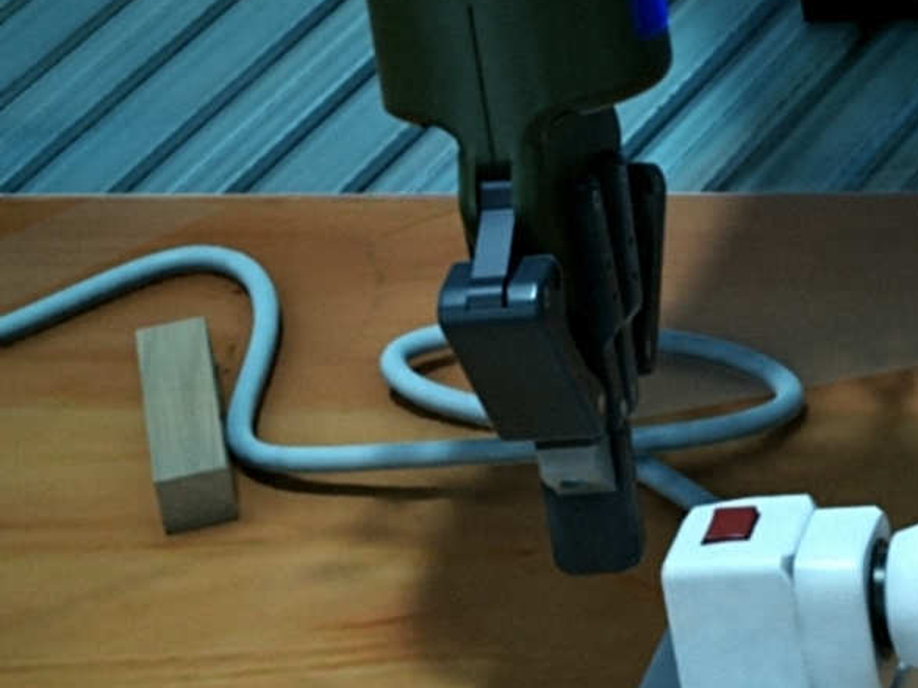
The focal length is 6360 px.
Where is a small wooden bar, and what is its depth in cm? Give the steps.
Location: (202, 473)
Endpoints: (147, 431), (223, 419)
Span in the image = √((223 − 147)² + (431 − 419)²) = 77 px
Real span ≈ 2.3 cm
Distance = focal length × real span ÷ span in the image = 6360 × 2.3 ÷ 77 = 190.0 cm
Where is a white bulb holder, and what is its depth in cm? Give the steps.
Location: (757, 663)
Endpoints: (669, 625), (869, 610)
Span in the image = √((869 − 669)² + (625 − 610)²) = 201 px
Real span ≈ 5.3 cm
Distance = focal length × real span ÷ span in the image = 6360 × 5.3 ÷ 201 = 167.7 cm
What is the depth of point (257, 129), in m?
2.203
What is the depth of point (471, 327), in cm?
157.4
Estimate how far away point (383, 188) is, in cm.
213.1
